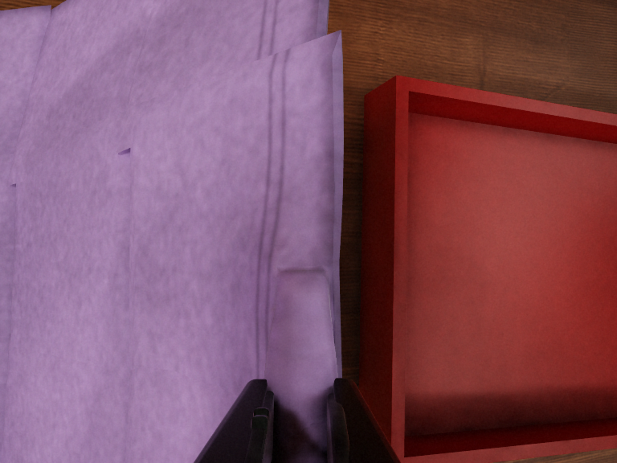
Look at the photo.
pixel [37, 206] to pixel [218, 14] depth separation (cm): 5
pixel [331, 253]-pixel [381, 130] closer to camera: pixel [331, 253]
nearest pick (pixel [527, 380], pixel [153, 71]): pixel [153, 71]
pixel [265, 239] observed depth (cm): 12
